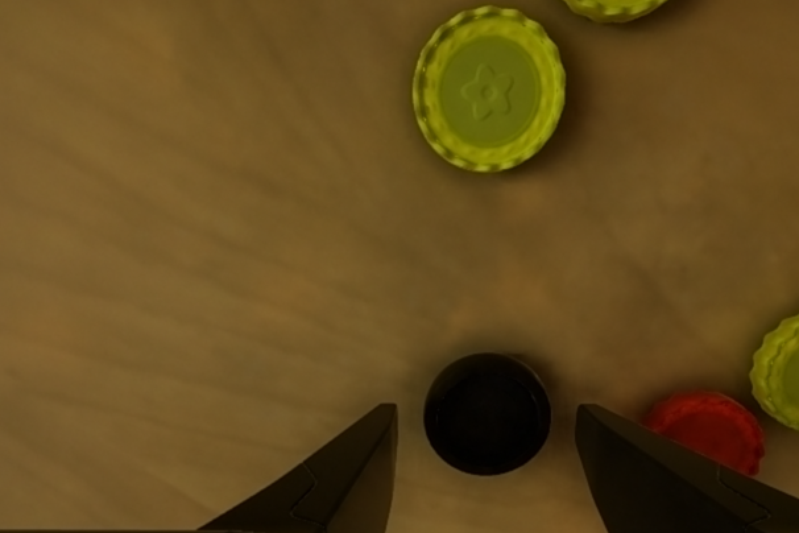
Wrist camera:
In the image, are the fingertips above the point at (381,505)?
Yes.
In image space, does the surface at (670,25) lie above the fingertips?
Yes.
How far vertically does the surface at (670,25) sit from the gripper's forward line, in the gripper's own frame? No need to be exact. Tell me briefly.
Move 9 cm up.
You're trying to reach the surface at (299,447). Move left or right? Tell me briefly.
I'm going with left.
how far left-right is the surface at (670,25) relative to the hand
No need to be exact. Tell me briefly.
About 4 cm right.
